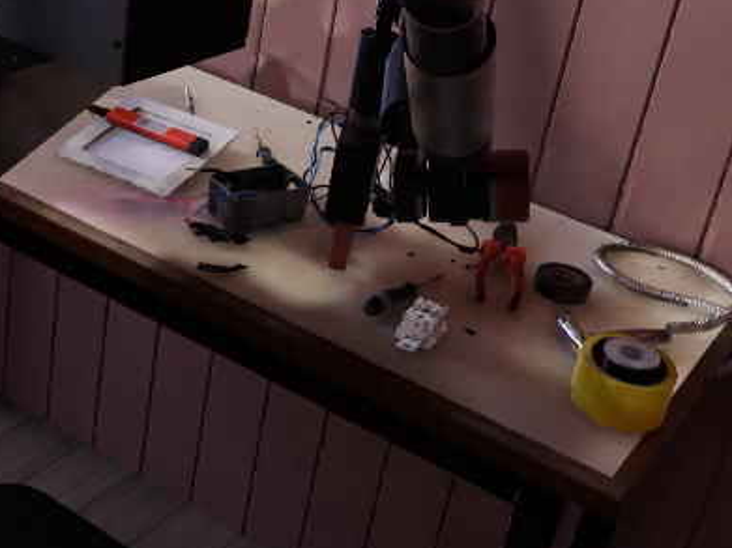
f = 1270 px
distance camera the black tape roll near (573, 290)
In centimeters, please.
144
distance camera the silver flexible hose near (731, 360)
In centimeters, please.
145
distance camera the surface at (279, 475)
In centimeters, please.
209
distance camera the surface at (347, 210)
In centimeters, please.
133
distance camera the white square led panel light near (122, 161)
In centimeters, please.
155
distance camera the surface at (15, 227)
In centimeters, please.
156
